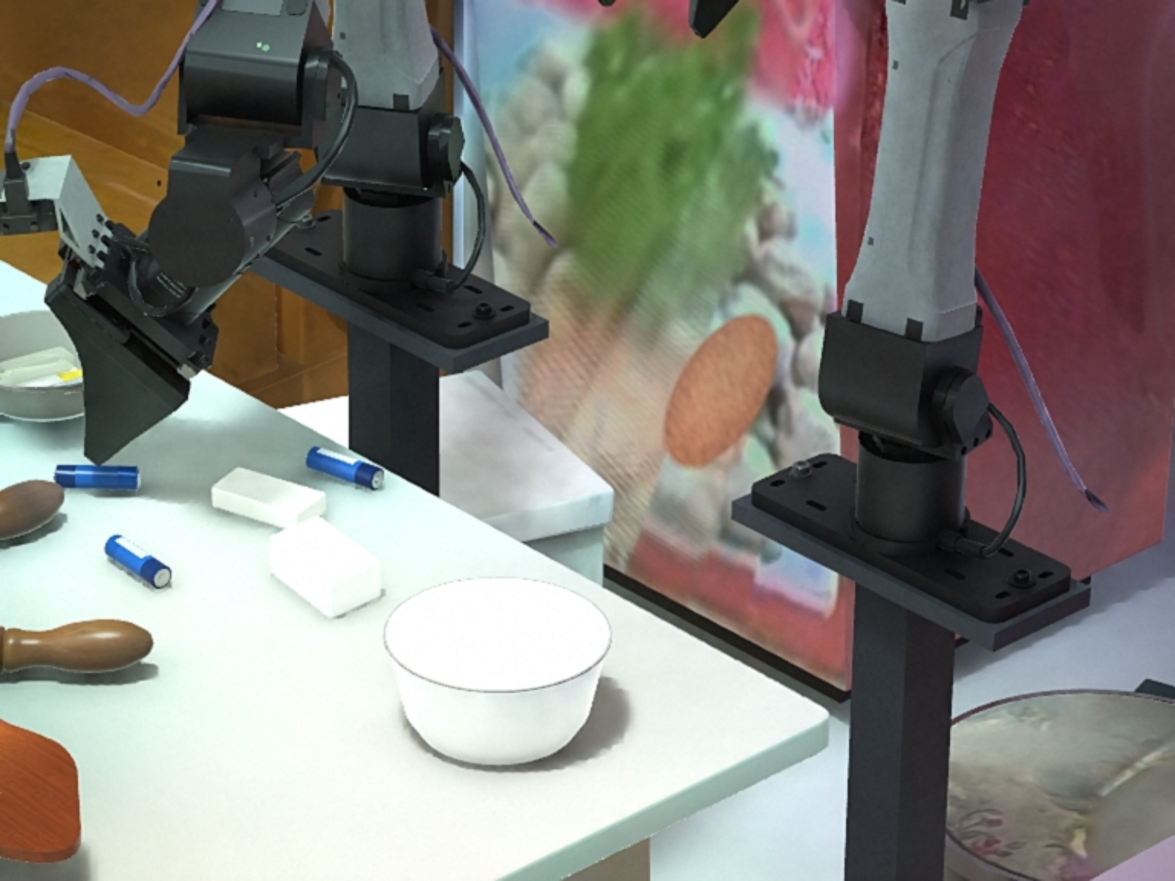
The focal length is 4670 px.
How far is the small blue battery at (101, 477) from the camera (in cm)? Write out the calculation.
True size ≈ 5.1 cm
Edge pixels: (53, 476), (140, 478)
Size in pixels = sqrt((140 - 53)^2 + (478 - 476)^2) = 87 px
Distance = focal length * true size / size in pixels = 4670 * 5.1 / 87 = 273.8 cm
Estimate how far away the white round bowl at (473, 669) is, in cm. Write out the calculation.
True size ≈ 10.9 cm
Edge pixels: (394, 670), (601, 670)
Size in pixels = 601 - 394 = 207 px
Distance = focal length * true size / size in pixels = 4670 * 10.9 / 207 = 245.9 cm
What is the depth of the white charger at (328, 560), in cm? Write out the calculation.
True size ≈ 4.5 cm
Edge pixels: (301, 596), (347, 537)
Size in pixels = sqrt((347 - 301)^2 + (596 - 537)^2) = 75 px
Distance = focal length * true size / size in pixels = 4670 * 4.5 / 75 = 280.2 cm
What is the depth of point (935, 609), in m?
2.625
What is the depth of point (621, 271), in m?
3.542
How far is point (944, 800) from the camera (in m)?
2.763
